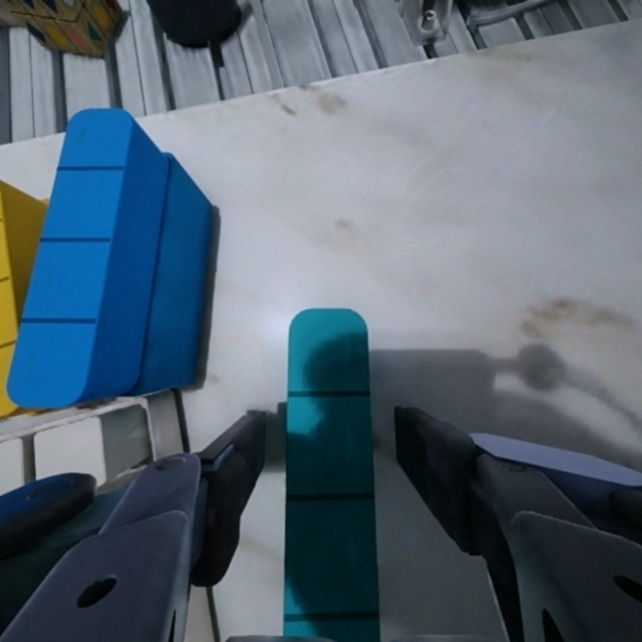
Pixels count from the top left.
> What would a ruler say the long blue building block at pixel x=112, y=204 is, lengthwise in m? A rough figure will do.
About 0.12 meters.
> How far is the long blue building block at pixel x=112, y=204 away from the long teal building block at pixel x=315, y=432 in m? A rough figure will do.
About 0.12 meters.
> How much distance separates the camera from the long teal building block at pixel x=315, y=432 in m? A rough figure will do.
About 0.06 meters.
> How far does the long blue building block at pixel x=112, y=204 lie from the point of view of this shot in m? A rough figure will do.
About 0.08 meters.
